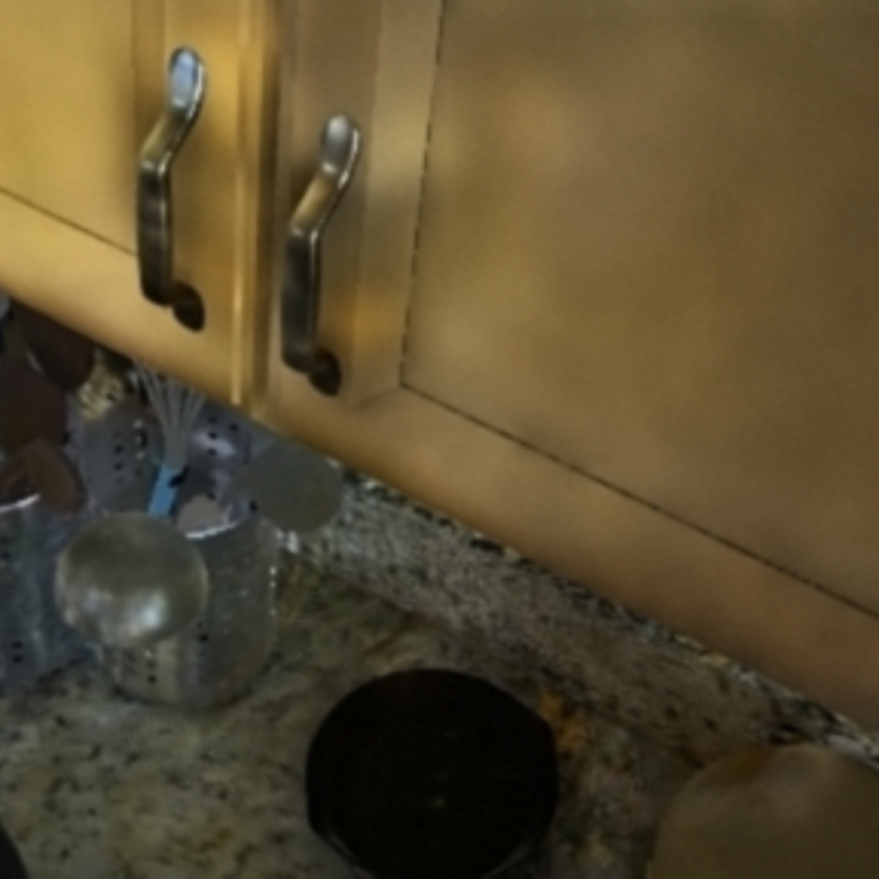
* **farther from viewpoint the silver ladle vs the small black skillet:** The small black skillet.
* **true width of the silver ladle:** 8.1 cm.
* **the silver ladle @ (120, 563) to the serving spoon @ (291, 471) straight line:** 10.4 cm.
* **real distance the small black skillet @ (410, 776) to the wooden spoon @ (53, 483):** 30.6 cm.
